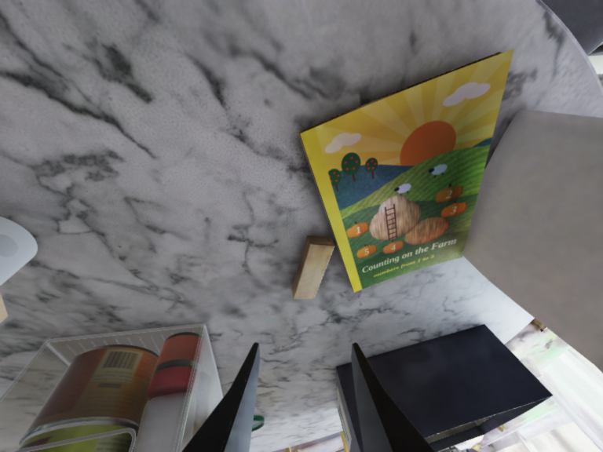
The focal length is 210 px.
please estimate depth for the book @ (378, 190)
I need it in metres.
0.171m

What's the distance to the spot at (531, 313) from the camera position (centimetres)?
17.1cm

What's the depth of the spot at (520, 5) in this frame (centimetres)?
12.7cm

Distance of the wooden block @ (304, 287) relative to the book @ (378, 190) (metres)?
0.120m

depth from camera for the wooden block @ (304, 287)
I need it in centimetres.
21.5cm

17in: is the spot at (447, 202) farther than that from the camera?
no

